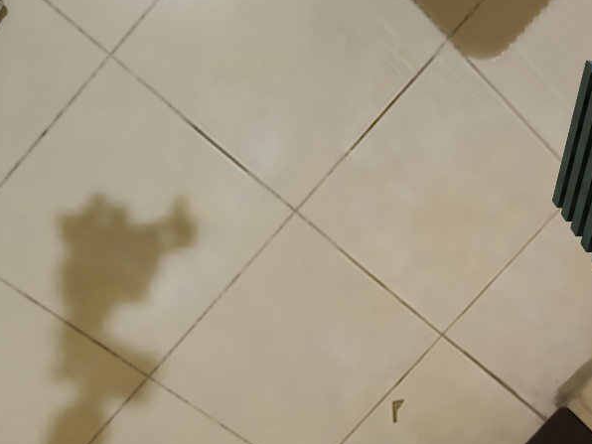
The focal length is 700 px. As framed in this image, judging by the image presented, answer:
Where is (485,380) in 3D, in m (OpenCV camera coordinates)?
(0.390, 0.328, 1.430)

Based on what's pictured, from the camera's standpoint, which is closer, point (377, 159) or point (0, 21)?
point (0, 21)

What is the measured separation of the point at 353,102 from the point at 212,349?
51.4cm

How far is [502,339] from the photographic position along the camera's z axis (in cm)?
140.9

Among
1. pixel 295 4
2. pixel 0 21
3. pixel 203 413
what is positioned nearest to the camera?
pixel 0 21

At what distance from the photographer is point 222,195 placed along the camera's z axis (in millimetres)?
1216

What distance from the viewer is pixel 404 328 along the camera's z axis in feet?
4.457

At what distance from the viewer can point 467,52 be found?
1.228 m

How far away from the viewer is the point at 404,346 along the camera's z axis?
4.493 ft

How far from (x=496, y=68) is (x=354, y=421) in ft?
2.404

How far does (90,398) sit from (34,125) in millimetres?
495

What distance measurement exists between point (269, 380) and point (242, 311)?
15.5 cm

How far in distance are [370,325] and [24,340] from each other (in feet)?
2.043

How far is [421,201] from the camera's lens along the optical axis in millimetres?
1290

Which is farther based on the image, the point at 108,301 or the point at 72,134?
the point at 108,301

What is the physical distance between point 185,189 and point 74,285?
0.251 metres

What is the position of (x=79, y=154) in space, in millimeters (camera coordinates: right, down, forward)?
(-350, -110, 1152)

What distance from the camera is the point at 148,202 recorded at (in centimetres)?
119.5

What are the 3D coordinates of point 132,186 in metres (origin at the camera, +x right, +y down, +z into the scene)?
(-0.273, -0.060, 1.182)

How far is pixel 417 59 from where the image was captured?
3.984 ft

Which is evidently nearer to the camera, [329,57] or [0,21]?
[0,21]

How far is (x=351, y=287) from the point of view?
1312 millimetres

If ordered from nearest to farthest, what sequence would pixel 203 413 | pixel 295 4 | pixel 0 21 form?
pixel 0 21 → pixel 295 4 → pixel 203 413
